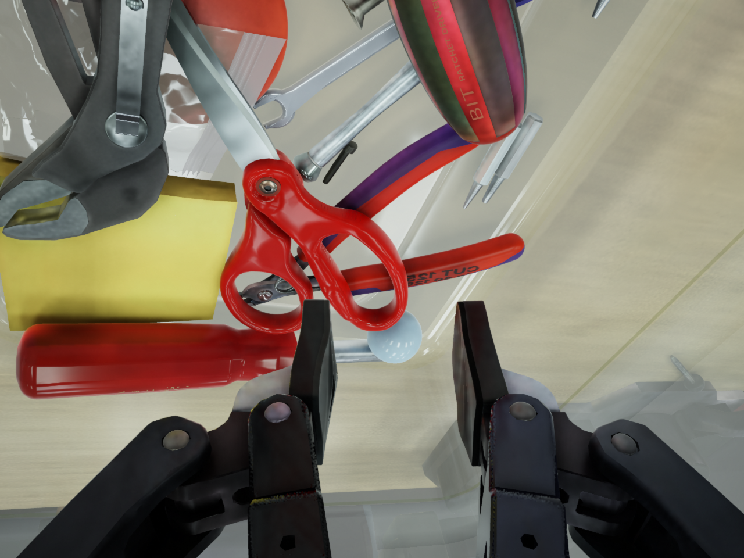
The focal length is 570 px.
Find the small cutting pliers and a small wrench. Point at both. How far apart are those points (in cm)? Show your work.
Small cutting pliers: pixel (444, 142), depth ≈ 19.8 cm
Small wrench: pixel (352, 60), depth ≈ 18.1 cm
Gap across the image ≈ 3.8 cm
Depth gap = 19.8 - 18.1 = 1.7 cm
Total distance = sqrt(gap across the image^2 + depth gap^2) = sqrt(3.8^2 + 1.7^2) = 4.2 cm
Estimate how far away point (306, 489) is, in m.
0.096
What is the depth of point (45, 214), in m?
0.172
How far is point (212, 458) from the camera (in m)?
0.109
